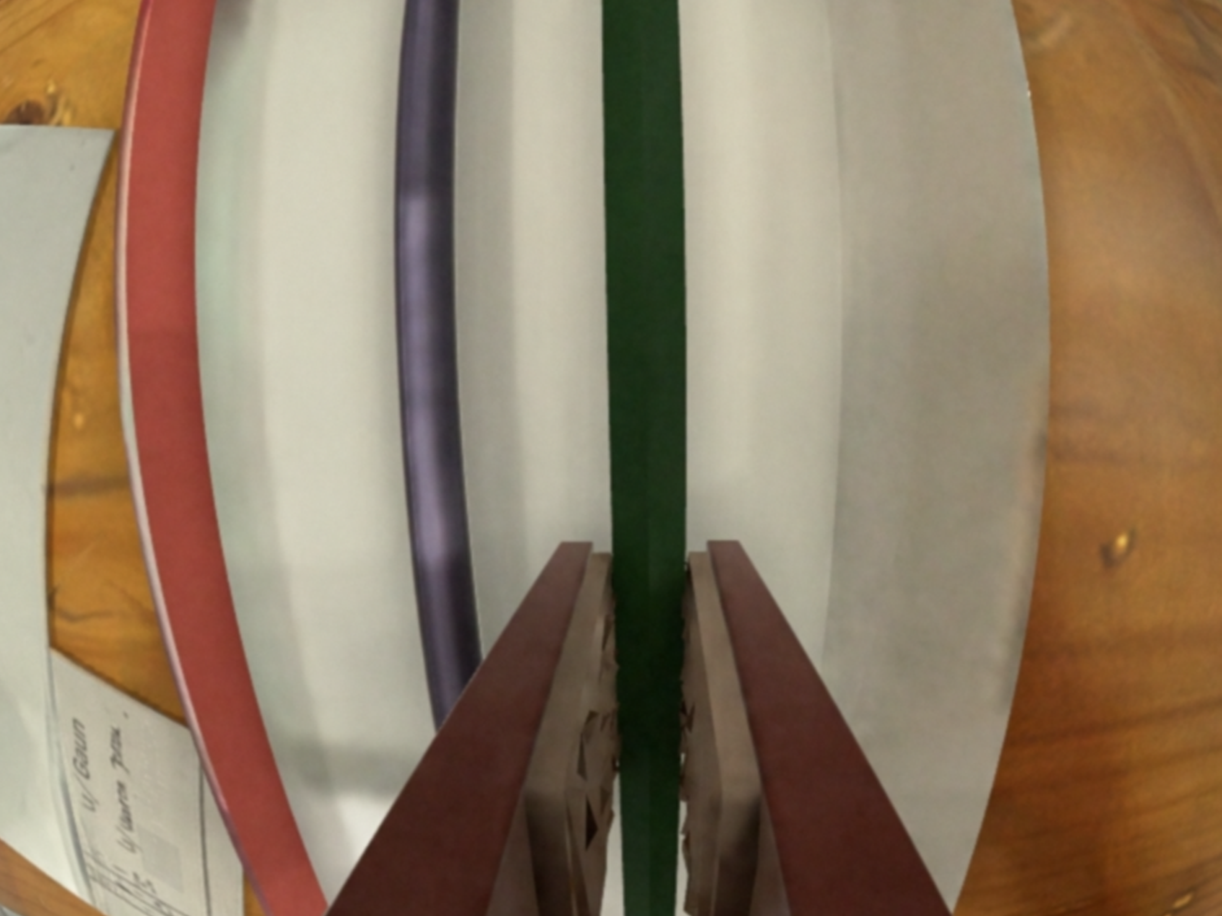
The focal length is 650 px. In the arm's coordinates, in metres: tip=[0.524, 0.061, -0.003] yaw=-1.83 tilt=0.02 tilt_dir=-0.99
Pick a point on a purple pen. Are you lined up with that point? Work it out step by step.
Purple pen: pixel (422, 20)
Spot straight below the gripper: (649, 602)
Gap right in the picture: about -0.024 m
Gap up in the picture: about 0.072 m
Picture right, in the arm's axes = (cos(yaw), sin(yaw)) = (cos(-1.83), sin(-1.83)) = (-0.256, -0.967)
Picture up, in the arm's axes = (-sin(yaw), cos(yaw)) = (0.967, -0.256)
Move = gap right * picture right + gap up * picture up = -0.024 * (-0.256, -0.967) + 0.072 * (0.967, -0.256) = (0.076, 0.005) m
Goal = tip + move = (0.524, 0.061) + (0.076, 0.005) = (0.600, 0.066) m
Distance to move = sqrt(0.076^2 + 0.005^2) = 0.076 m
Lined up (within 0.02 m)? 0.076 >= 0.02, so no
